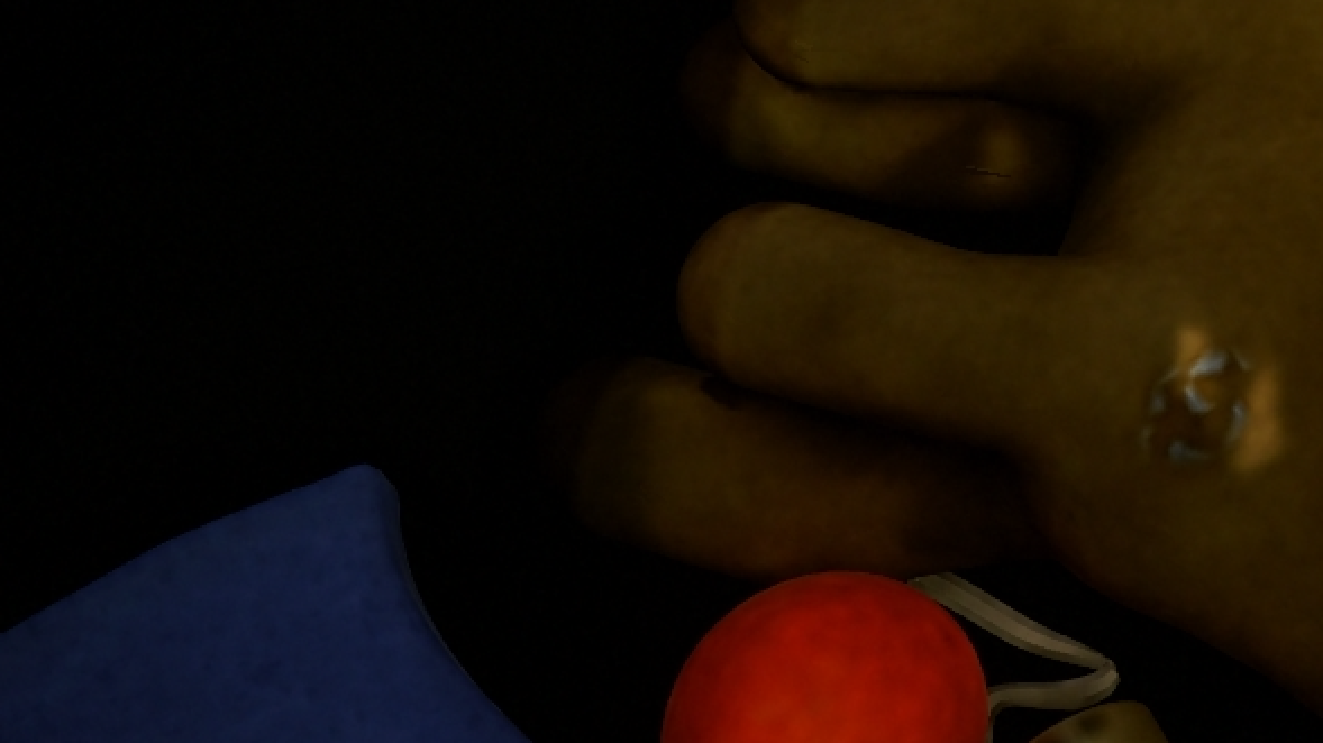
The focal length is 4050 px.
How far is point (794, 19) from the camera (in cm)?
58.4
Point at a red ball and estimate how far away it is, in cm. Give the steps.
Pixel: (861, 705)
Edge pixels: (660, 731), (986, 731)
Size in the image = 986 − 660 = 326 px
Physical size ≈ 4.4 cm
Depth = focal length × physical size / size in the image = 4050 × 4.4 / 326 = 54.7 cm
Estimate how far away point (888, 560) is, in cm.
56.8
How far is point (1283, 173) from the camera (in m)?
0.56
